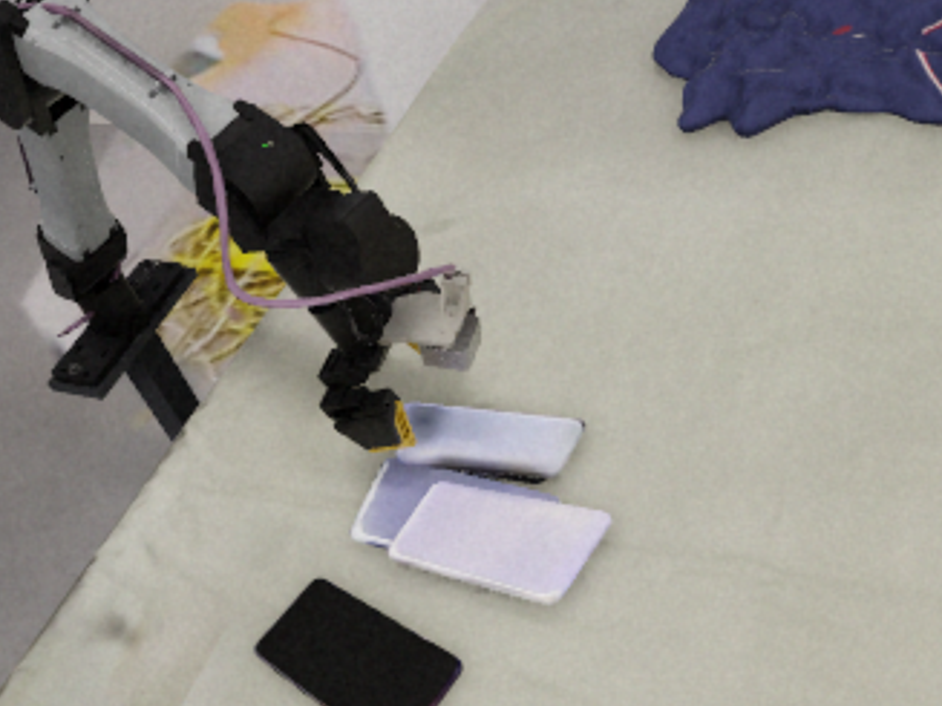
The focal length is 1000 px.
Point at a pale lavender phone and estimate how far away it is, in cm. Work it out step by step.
Location: (545, 537)
Edge pixels: (409, 517), (586, 561)
Apparent size = sqrt((586 - 409)^2 + (561 - 517)^2) = 182 px
Physical size ≈ 16.0 cm
Distance from the camera = focal length * physical size / apparent size = 1000 * 16.0 / 182 = 87.9 cm
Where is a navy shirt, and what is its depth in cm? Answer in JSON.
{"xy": [808, 56], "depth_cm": 111.4}
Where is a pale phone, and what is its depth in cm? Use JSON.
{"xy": [511, 439], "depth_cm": 89.5}
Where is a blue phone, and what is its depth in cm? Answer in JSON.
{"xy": [381, 514], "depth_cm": 89.4}
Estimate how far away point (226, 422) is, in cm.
104.0
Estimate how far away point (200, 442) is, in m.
1.031
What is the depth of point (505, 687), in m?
0.763
